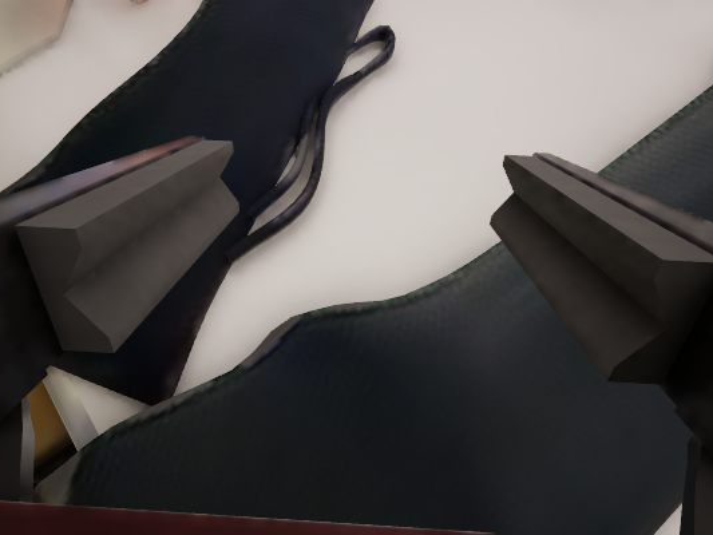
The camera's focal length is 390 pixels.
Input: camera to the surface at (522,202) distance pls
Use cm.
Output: 9.8 cm
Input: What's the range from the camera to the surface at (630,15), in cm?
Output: 27.7 cm
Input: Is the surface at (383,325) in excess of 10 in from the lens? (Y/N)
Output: N
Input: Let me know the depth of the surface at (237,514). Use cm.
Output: 14.0 cm
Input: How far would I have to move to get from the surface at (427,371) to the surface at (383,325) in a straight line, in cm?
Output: 2.4 cm
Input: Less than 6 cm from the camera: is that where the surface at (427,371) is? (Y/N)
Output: N
